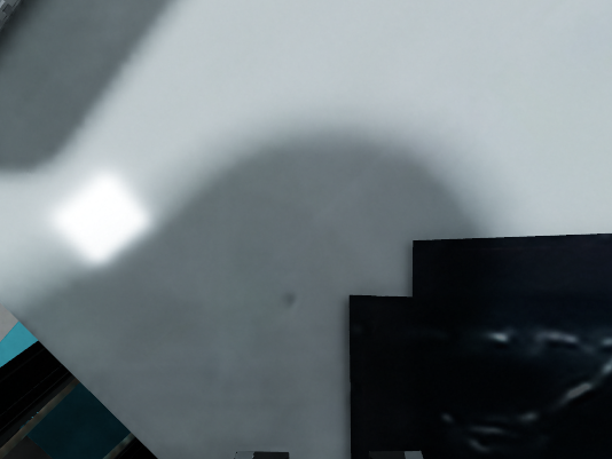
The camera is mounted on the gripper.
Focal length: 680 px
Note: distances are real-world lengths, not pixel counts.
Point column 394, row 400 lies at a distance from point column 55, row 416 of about 78 cm.
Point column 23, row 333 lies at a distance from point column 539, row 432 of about 81 cm.
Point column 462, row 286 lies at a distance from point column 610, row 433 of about 7 cm.
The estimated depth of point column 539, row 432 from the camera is 24 cm.
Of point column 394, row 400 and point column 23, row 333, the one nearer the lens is point column 394, row 400.
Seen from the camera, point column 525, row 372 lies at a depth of 24 cm.
